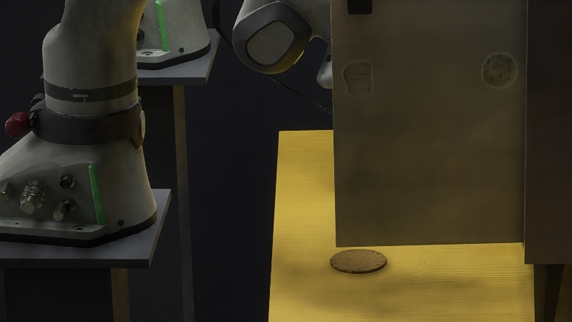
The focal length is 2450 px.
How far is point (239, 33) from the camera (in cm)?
311.2
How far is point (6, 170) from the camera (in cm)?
291.9
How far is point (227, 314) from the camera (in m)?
4.45
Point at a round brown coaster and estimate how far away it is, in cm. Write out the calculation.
Pixel: (377, 260)
Opposite edges: (329, 261), (387, 261)
Span in pixels = 387 - 329 = 58 px
Actual span ≈ 7.8 cm
Depth = focal length * actual span / span in pixels = 2450 * 7.8 / 58 = 329.5 cm
